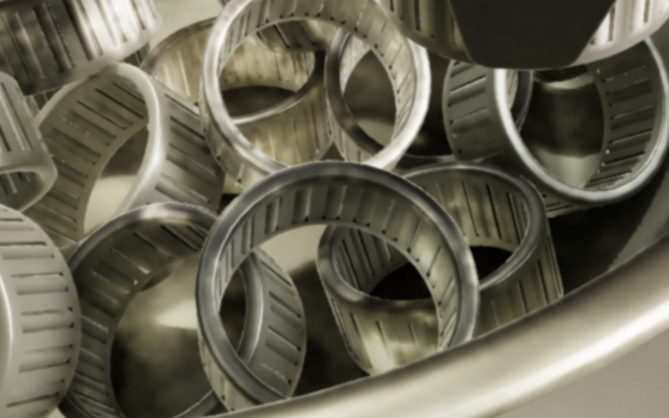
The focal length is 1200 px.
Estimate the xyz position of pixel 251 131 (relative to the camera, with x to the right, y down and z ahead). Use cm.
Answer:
(-1.4, -1.3, 20.7)

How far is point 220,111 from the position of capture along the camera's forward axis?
178 millimetres

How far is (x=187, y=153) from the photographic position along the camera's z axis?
0.186 m

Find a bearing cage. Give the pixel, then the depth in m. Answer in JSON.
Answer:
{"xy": [285, 3], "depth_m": 0.191}

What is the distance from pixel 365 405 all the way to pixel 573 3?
42 millimetres

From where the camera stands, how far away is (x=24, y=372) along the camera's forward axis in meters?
0.153

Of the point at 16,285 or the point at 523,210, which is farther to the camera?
the point at 523,210

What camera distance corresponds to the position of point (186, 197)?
18.6 cm

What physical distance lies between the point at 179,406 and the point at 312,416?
0.258ft

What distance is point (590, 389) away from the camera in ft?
0.599

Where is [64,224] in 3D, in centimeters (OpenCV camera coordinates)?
(-4.6, 0.3, 20.6)

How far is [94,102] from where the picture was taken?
20.3 cm

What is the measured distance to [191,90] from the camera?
23.5 centimetres

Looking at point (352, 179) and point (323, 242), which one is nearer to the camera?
point (352, 179)

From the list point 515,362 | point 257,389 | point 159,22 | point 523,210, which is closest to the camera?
point 515,362

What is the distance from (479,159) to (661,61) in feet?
0.113

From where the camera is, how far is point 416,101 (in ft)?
0.597

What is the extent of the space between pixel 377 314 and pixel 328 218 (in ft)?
0.050
